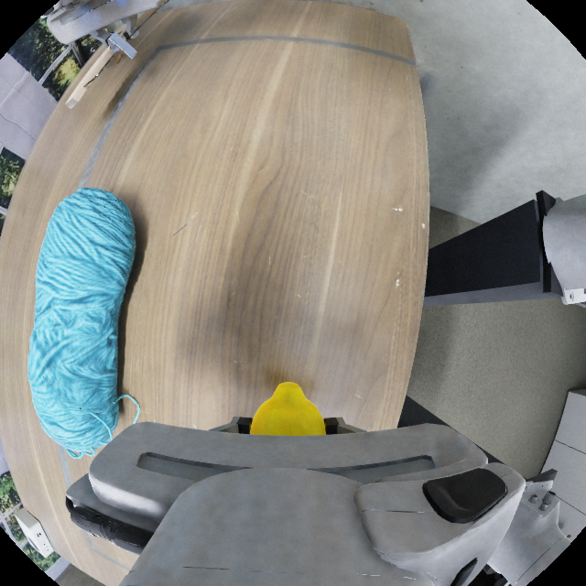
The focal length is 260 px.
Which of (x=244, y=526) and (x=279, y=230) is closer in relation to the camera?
(x=244, y=526)

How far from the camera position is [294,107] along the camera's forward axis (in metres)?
0.275

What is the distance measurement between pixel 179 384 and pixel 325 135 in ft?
1.095

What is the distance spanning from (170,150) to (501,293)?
2.040ft

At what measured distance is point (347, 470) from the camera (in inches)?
3.89

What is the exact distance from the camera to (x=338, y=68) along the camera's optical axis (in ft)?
0.926

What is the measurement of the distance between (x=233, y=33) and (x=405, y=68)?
313mm

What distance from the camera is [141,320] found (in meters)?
0.256

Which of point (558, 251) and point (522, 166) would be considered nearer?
point (558, 251)

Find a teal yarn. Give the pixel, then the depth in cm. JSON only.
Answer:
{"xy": [70, 329], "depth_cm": 17.1}

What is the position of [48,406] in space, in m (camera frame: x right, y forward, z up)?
(-0.224, 0.143, -0.104)

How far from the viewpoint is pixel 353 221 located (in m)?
0.264

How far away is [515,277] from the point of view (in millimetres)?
323

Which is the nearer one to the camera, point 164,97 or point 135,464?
point 135,464

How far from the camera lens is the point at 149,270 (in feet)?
0.851

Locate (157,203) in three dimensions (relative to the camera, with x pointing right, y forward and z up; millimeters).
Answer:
(-162, 265, 106)

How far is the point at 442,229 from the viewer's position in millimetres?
1154

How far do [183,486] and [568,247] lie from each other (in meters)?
0.480
